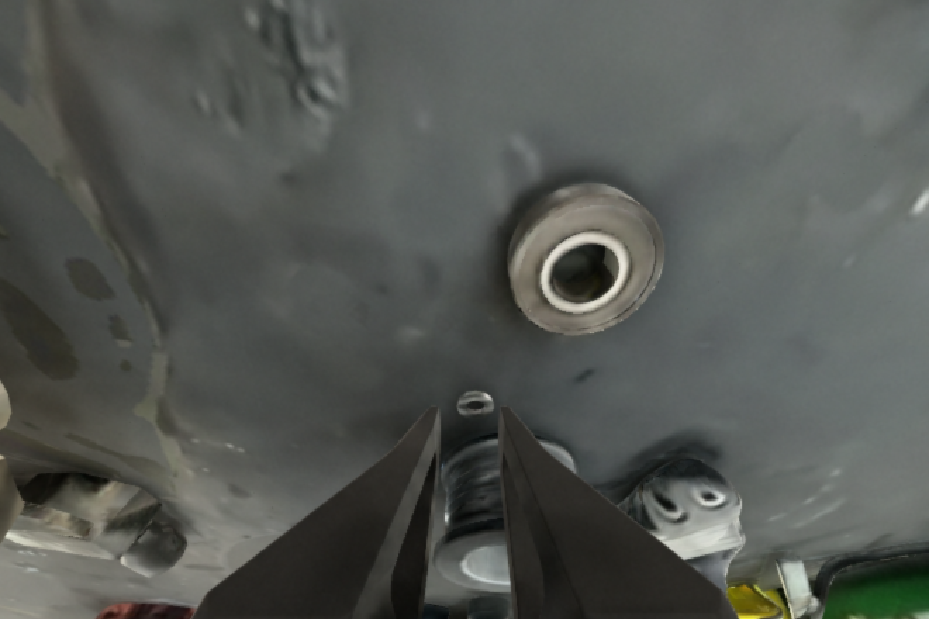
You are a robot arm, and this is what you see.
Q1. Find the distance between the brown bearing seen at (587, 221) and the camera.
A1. 0.071 m, roughly.

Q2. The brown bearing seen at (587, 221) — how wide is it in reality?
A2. Around 0.035 m across.

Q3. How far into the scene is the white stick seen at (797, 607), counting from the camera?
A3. 0.190 m or so.

